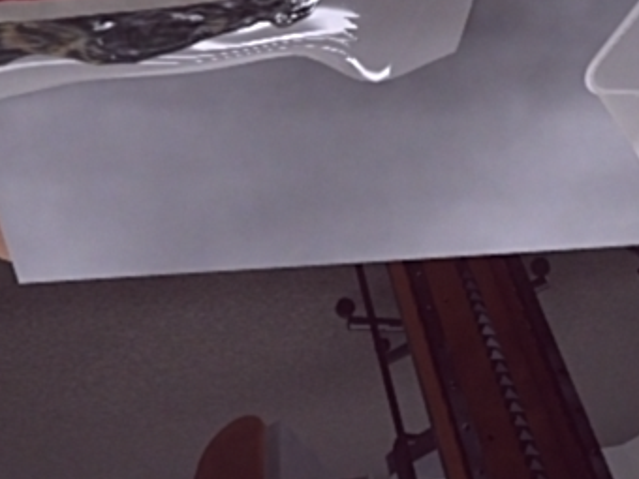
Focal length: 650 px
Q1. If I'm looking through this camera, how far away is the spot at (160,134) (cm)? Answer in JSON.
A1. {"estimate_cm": 25.8}

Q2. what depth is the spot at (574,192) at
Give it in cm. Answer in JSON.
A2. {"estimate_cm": 35.4}

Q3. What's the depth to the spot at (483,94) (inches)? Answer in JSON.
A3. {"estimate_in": 10.7}

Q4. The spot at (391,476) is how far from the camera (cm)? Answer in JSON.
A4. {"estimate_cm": 170.5}

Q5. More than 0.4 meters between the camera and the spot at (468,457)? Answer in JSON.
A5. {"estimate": true}

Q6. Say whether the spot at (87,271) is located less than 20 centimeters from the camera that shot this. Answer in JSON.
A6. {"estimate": false}

